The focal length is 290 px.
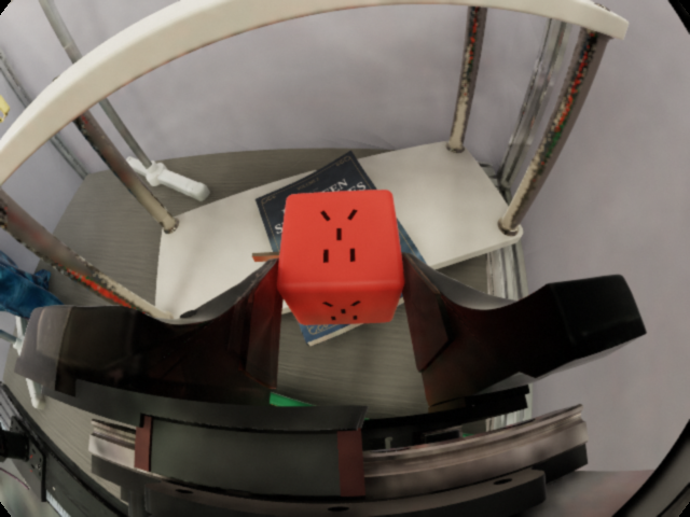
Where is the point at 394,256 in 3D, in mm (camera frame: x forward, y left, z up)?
(136, -23, 1)

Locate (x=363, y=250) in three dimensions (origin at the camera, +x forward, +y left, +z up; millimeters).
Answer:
(139, -9, 4)

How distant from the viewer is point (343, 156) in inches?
14.78

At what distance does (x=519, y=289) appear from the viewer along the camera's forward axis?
40.6 centimetres

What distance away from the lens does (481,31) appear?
0.778 ft

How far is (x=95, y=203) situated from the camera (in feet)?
1.90

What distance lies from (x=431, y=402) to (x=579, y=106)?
24.8 cm

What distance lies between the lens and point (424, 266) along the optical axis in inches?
4.66

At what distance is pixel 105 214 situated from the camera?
545 mm

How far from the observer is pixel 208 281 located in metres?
0.34

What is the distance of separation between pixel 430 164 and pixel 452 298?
367 mm

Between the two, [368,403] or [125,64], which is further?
[368,403]

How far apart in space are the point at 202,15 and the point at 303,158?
46.8cm

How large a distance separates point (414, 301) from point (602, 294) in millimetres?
85

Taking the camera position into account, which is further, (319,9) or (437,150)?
(437,150)

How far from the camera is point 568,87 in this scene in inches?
6.11

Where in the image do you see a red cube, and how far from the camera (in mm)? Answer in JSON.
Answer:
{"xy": [352, 237], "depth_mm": 142}

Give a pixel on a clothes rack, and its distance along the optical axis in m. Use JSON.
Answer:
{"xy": [183, 186], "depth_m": 0.507}
